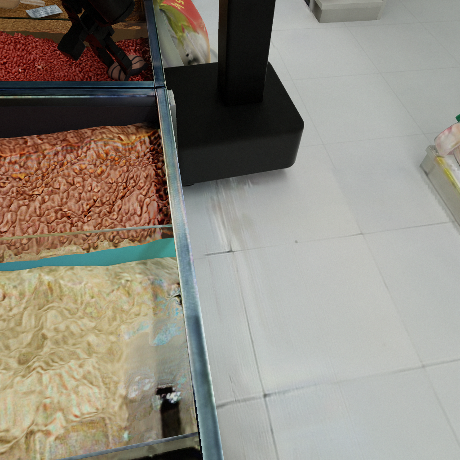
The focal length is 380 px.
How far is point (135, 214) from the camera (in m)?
0.865
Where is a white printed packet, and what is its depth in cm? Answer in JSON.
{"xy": [52, 11], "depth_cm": 125.2}
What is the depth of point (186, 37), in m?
1.929
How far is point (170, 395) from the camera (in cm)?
71.9
